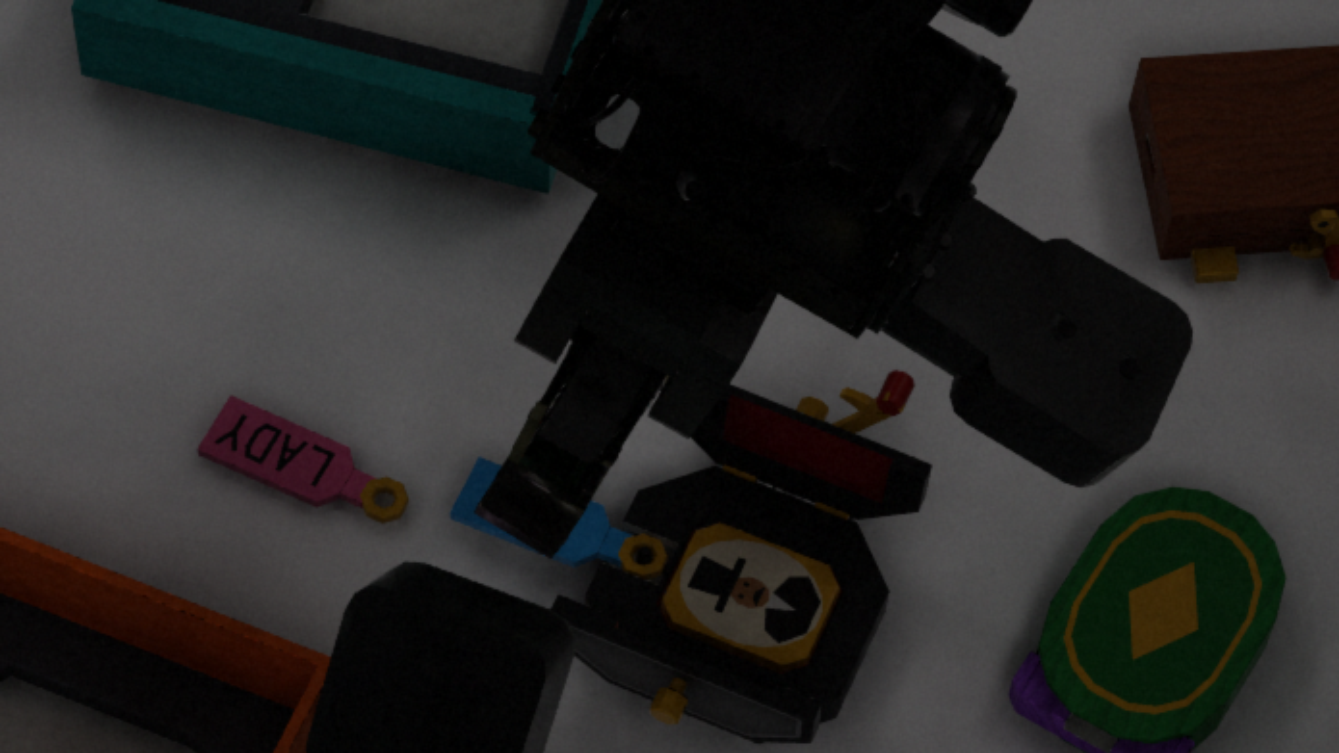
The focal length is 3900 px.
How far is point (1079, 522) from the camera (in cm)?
122.4
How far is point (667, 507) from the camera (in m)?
1.201
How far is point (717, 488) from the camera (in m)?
1.205
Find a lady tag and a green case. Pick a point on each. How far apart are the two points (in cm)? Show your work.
Lady tag: pixel (289, 468), depth ≈ 121.2 cm
Green case: pixel (1164, 661), depth ≈ 117.7 cm
Gap across the image ≈ 27.4 cm
Depth gap = 121.2 − 117.7 = 3.5 cm
Distance = √(gap across the image² + depth gap²) = √(27.4² + 3.5²) = 27.6 cm
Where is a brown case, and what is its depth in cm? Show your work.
Position in the image: (1253, 180)
Opposite edges: (1264, 50), (1278, 252)
Size in pixels = √((1278 − 1264)² + (252 − 50)²) = 202 px
Actual size ≈ 6.8 cm
Depth = focal length × actual size / size in pixels = 3900 × 6.8 / 202 = 131.3 cm
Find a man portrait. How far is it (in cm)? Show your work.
Position in the image: (735, 611)
Opposite edges: (678, 567), (824, 627)
Size in pixels = √((824 − 678)² + (627 − 567)²) = 158 px
Actual size ≈ 4.8 cm
Depth = focal length × actual size / size in pixels = 3900 × 4.8 / 158 = 118.5 cm
